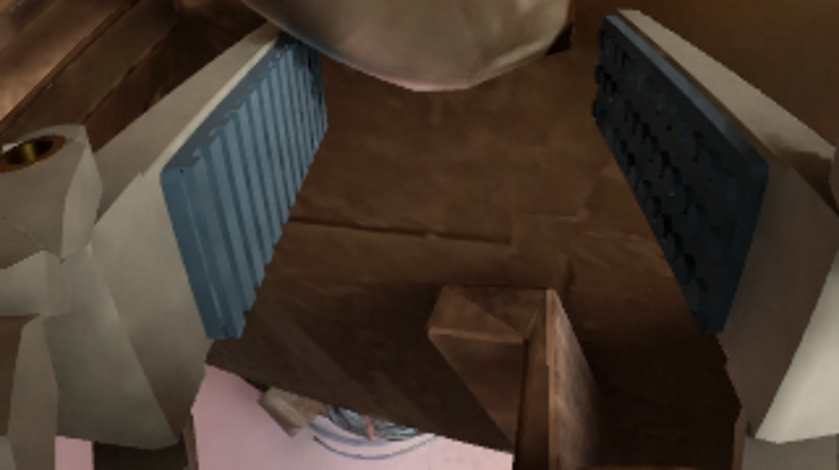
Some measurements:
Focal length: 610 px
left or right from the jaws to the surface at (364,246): left
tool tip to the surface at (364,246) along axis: 63 millimetres
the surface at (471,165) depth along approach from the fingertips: 35 millimetres
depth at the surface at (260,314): 281 millimetres
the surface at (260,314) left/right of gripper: left
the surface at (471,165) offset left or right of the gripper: 5 millimetres right
